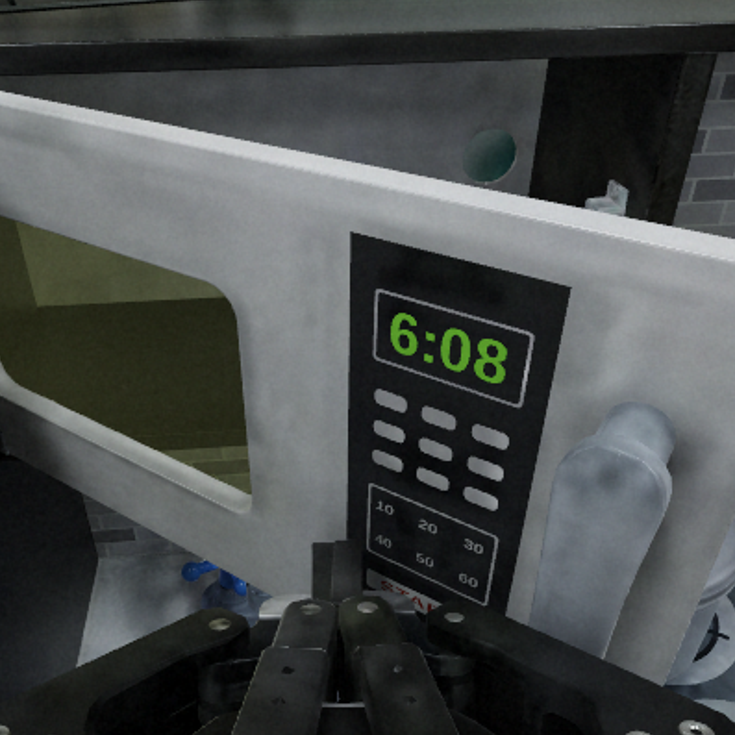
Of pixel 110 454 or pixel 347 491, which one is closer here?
pixel 347 491

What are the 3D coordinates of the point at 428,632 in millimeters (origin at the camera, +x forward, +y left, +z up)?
(152, -12, -53)

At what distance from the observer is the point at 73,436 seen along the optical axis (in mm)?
272

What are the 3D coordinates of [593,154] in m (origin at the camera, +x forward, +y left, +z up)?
(0.340, -0.099, 0.095)

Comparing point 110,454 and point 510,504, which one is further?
point 110,454

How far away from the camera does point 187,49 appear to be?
23.9cm

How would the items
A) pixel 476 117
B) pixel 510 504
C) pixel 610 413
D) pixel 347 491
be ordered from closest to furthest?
1. pixel 610 413
2. pixel 510 504
3. pixel 347 491
4. pixel 476 117

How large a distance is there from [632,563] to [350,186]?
3.56 inches

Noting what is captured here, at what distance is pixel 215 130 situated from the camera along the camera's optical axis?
1.238 ft

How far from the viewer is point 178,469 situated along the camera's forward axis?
0.255 m

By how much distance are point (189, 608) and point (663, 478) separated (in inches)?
17.04

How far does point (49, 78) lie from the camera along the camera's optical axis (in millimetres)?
352

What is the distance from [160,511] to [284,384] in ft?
0.322

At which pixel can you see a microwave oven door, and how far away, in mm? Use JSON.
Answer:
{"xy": [328, 352], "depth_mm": 183}

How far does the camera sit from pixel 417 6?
292 millimetres

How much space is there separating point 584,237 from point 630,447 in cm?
3.8

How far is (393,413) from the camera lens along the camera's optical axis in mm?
181

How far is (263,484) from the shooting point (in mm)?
224
